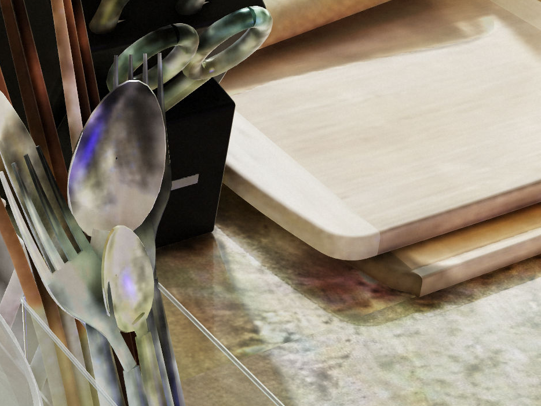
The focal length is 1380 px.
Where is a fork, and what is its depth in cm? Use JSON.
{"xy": [66, 290], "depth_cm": 51.2}
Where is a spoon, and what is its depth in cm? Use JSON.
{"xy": [108, 199], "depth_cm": 52.4}
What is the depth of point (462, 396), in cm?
76.1
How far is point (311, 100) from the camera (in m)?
0.958
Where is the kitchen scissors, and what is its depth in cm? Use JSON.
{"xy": [184, 38], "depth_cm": 68.6}
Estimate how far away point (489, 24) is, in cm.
107.0
